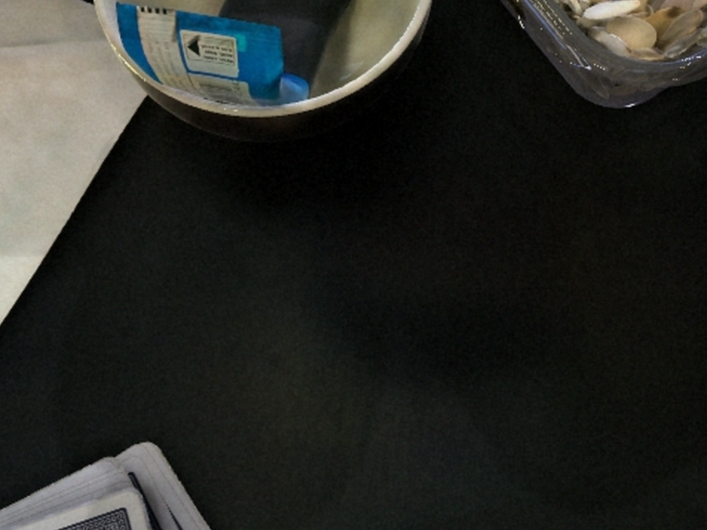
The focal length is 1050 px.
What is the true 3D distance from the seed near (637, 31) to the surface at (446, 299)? 4.5 inches
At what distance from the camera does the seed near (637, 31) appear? 14.4 inches
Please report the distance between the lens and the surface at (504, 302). 14.9 inches
